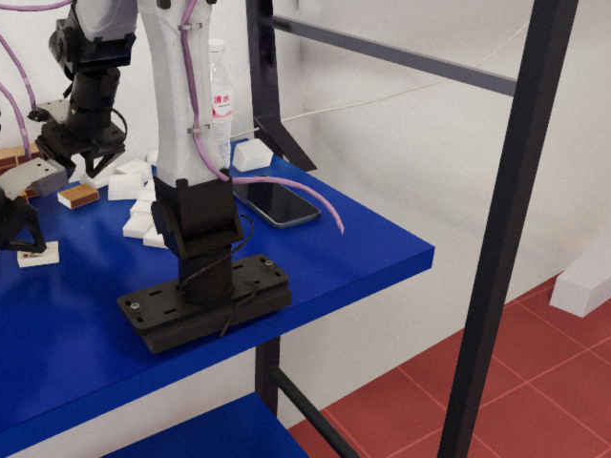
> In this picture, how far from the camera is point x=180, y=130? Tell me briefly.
In camera coordinates, point x=180, y=130 has a depth of 706 mm.
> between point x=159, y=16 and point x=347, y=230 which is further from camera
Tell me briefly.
For point x=159, y=16 versus point x=347, y=230, the deeper object is point x=347, y=230.
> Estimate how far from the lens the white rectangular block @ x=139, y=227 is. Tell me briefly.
The depth of the white rectangular block @ x=139, y=227 is 982 mm.
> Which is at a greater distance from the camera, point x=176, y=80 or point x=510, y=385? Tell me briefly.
Depth comparison of point x=176, y=80 and point x=510, y=385: the farther is point x=510, y=385.
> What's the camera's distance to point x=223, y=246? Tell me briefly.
From the lens, point x=223, y=246 is about 780 mm away.
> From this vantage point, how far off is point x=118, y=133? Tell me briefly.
Point x=118, y=133 appears at a camera distance of 1002 mm.
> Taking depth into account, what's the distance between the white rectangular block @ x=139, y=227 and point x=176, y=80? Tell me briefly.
From the white rectangular block @ x=139, y=227 to point x=176, y=80 it is 349 mm.
